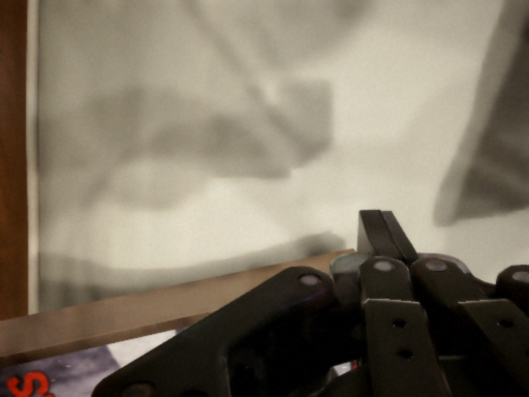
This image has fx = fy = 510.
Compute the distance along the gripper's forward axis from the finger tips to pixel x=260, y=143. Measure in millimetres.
Roughly 64 millimetres ahead of the tips.

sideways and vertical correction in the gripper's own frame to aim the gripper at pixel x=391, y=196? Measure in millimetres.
Go 25 millimetres to the right and 16 millimetres down.

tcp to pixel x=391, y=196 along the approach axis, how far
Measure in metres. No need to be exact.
Around 0.08 metres to go.

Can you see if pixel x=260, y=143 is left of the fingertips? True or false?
True

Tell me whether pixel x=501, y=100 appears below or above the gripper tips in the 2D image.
In the 2D image, pixel x=501, y=100 is above the gripper tips.

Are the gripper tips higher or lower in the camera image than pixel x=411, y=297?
The gripper tips are higher in the camera image.

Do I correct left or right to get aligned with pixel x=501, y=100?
Easy: right.

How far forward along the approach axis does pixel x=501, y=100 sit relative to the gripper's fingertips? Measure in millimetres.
Something like 108 millimetres.

